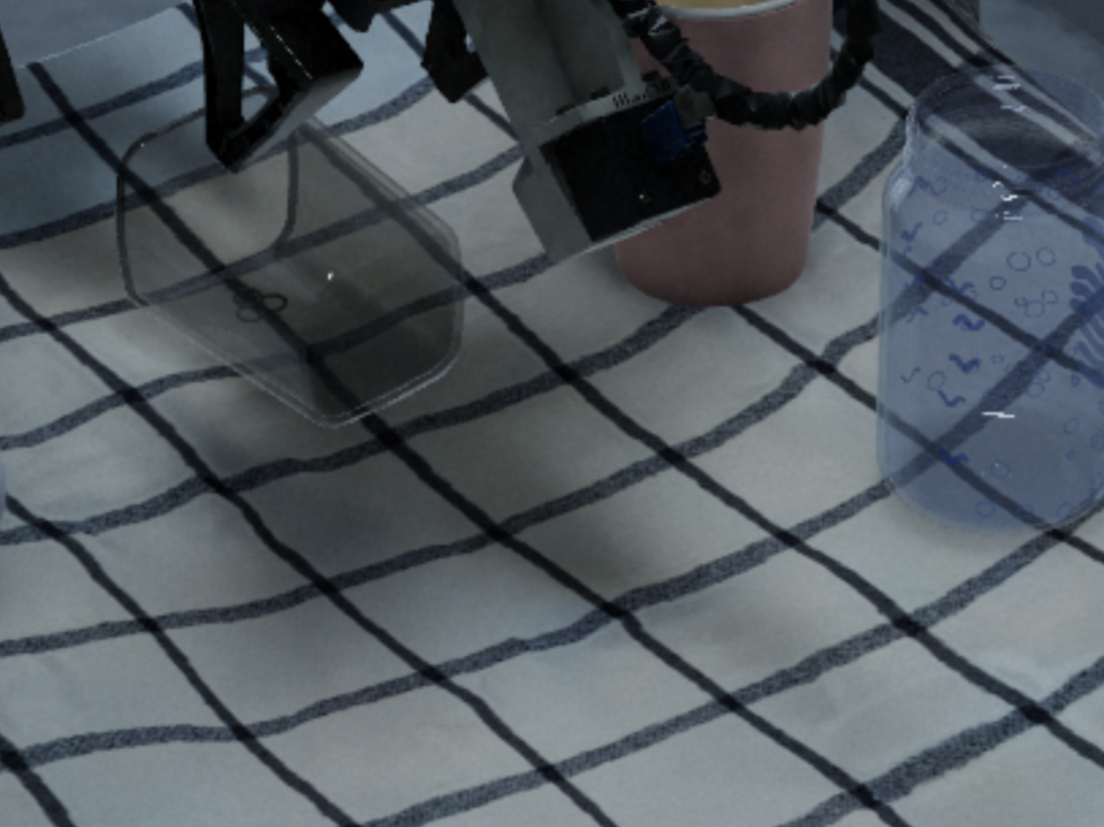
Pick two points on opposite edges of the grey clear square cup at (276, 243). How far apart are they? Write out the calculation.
Real span ≈ 11.5 cm
Edge pixels: (130, 148), (455, 361)
Span in the image = √((455 - 130)² + (361 - 148)²) = 389 px
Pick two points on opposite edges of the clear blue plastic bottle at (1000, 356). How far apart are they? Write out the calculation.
Real span ≈ 13.3 cm
Edge pixels: (992, 536), (1014, 65)
Span in the image = √((1014 - 992)² + (536 - 65)²) = 472 px
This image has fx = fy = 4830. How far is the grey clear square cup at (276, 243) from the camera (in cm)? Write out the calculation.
Depth = focal length · real span / span in the image = 4830 · 11.5 / 389 = 142.8 cm
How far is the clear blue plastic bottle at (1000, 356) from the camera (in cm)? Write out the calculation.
Depth = focal length · real span / span in the image = 4830 · 13.3 / 472 = 136.1 cm
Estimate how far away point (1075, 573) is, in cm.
135.7
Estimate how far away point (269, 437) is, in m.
1.403
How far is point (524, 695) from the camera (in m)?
1.306
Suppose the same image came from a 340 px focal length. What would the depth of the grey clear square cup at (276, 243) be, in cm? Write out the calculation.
Depth = focal length · real span / span in the image = 340 · 11.5 / 389 = 10.1 cm
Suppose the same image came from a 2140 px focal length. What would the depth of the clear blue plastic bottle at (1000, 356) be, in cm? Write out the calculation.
Depth = focal length · real span / span in the image = 2140 · 13.3 / 472 = 60.3 cm
